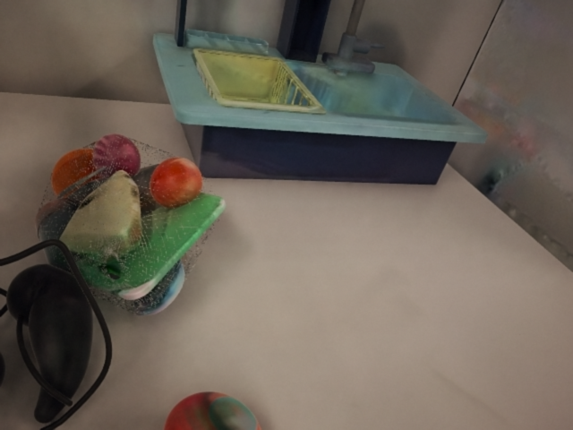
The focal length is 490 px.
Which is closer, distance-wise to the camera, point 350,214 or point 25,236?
point 25,236

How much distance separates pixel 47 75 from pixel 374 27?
525 mm

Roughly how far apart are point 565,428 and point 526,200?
42.8 centimetres

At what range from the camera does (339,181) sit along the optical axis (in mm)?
674

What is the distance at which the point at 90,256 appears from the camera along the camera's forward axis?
37.5 cm

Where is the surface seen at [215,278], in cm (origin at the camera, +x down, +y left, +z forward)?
(5.9, 6.6, 46.1)

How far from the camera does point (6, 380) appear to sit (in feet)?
1.090

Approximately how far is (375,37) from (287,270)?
21.01 inches

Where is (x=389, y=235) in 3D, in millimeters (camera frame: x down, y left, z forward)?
(24, -123, 589)

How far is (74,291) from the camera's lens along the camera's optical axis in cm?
35.3

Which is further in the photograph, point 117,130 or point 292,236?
point 117,130

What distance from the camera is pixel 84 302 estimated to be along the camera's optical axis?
0.353 m

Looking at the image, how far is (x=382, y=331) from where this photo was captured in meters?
0.450

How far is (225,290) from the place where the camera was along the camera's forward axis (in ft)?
1.475

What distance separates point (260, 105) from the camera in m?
0.567

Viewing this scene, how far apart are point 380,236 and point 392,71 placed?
367 millimetres

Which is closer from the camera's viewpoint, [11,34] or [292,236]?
[292,236]
